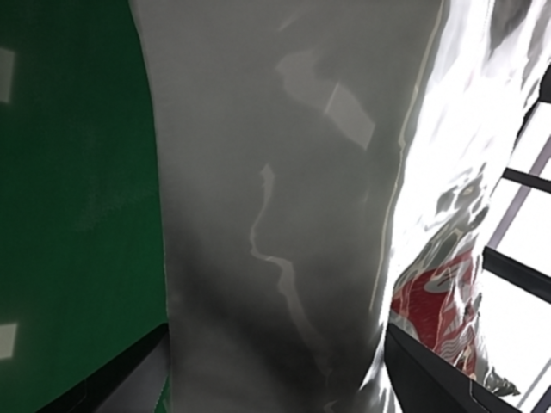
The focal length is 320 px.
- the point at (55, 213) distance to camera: 26.2 cm.
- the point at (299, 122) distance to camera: 7.0 cm.
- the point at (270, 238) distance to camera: 8.2 cm.
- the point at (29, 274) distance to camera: 26.9 cm.
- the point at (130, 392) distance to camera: 9.1 cm.
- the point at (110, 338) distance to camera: 34.4 cm.
